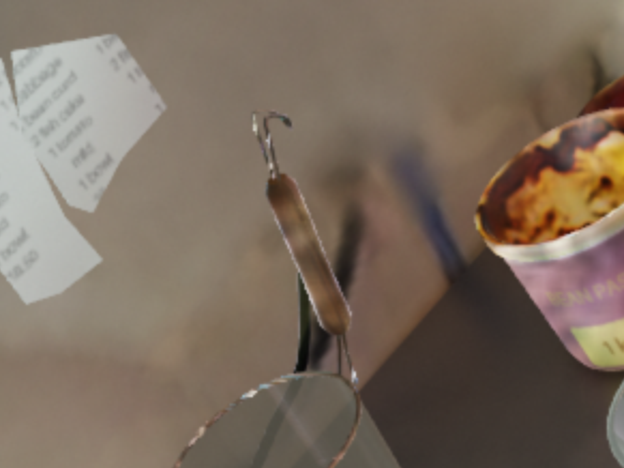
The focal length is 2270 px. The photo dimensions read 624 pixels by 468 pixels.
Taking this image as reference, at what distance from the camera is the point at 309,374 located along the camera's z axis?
1.609 m

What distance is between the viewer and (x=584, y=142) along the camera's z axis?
1726mm

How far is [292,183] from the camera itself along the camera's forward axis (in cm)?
151.7

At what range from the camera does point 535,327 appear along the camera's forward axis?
1.784 metres

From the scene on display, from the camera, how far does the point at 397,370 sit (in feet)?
6.029

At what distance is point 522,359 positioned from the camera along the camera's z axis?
1758mm

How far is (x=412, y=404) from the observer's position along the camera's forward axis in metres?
1.787

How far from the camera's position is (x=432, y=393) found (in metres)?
1.785

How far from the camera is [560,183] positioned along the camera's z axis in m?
1.739
